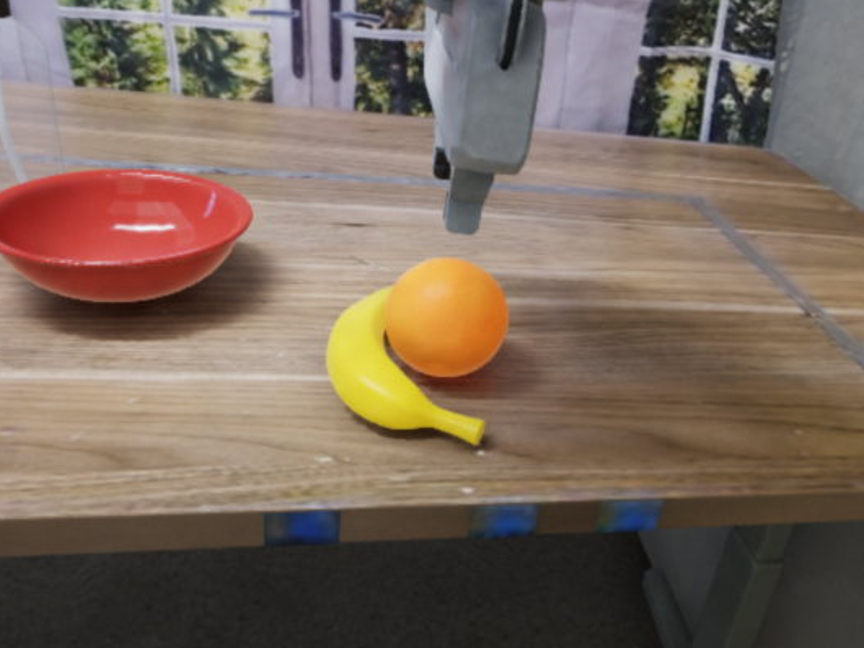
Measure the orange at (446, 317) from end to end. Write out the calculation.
Real span ≈ 7.5 cm
Endpoints: (385, 317), (508, 317)
Span in pixels = 508 - 385 = 123 px
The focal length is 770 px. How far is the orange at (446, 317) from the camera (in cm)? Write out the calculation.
Distance from the camera = focal length × real span / span in pixels = 770 × 7.5 / 123 = 47.0 cm
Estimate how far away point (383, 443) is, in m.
0.426
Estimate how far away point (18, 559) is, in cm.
133.0
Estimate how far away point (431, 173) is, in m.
0.837
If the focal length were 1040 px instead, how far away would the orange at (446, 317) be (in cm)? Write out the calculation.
Distance from the camera = focal length × real span / span in pixels = 1040 × 7.5 / 123 = 63.4 cm
